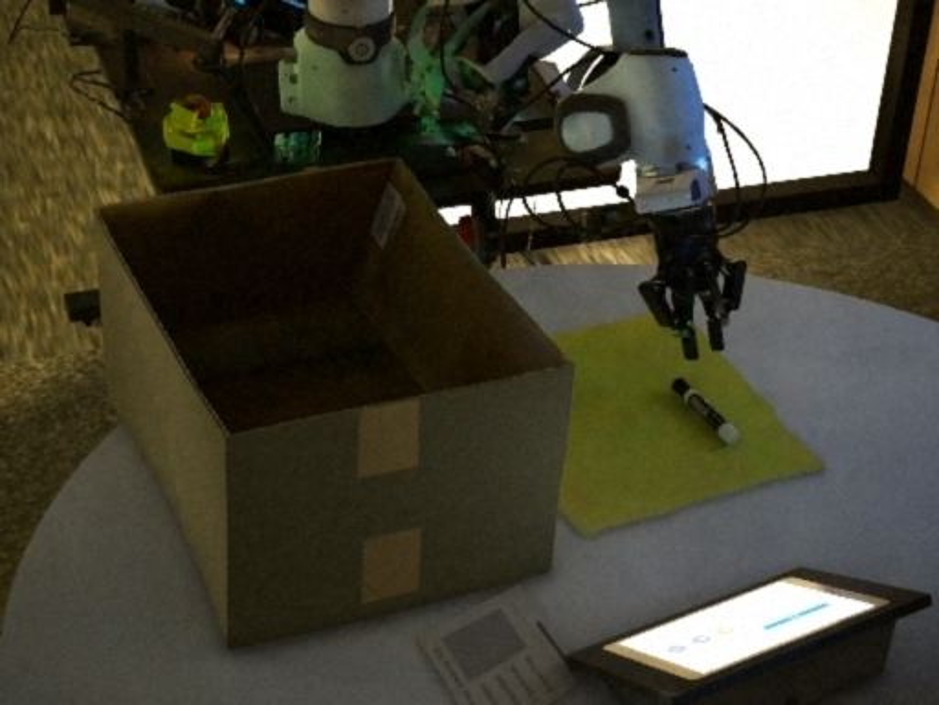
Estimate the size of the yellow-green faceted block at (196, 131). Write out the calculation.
Actual size ~ 9.3 cm
Edge pixels: (196, 95), (196, 167)
Apparent size = 167 - 95 = 72 px
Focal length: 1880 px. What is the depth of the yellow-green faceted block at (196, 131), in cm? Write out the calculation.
Depth = focal length * actual size / apparent size = 1880 * 9.3 / 72 = 242.8 cm
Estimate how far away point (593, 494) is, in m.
2.073
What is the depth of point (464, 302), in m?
2.000
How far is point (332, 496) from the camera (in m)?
1.795
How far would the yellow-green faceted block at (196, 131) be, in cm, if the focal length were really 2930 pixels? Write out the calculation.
Depth = focal length * actual size / apparent size = 2930 * 9.3 / 72 = 378.5 cm
